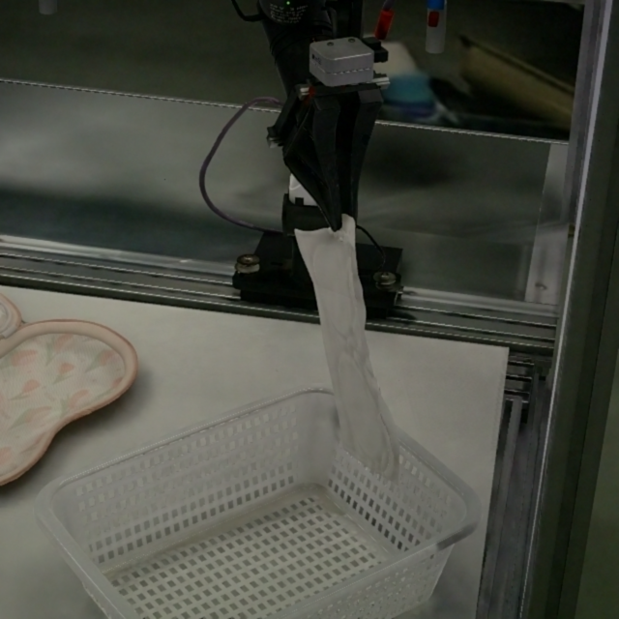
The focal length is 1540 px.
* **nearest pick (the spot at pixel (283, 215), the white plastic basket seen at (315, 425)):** white plastic basket seen at (315, 425)
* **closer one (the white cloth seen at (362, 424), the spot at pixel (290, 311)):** white cloth seen at (362, 424)
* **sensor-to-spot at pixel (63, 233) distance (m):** 2.00
